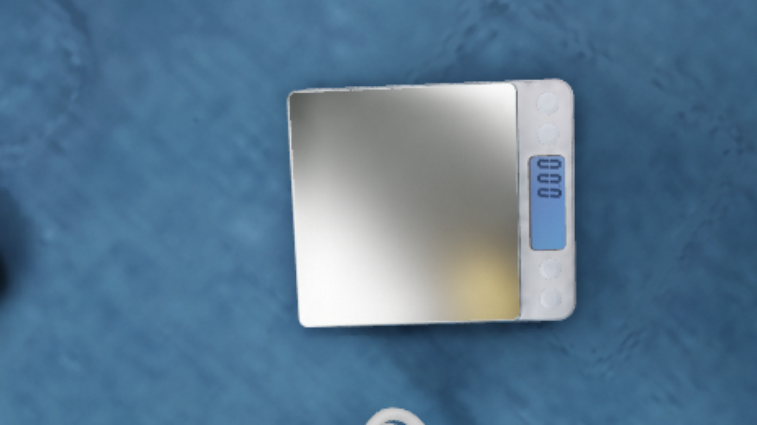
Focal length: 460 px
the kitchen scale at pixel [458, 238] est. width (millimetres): 120
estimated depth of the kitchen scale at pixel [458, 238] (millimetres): 193
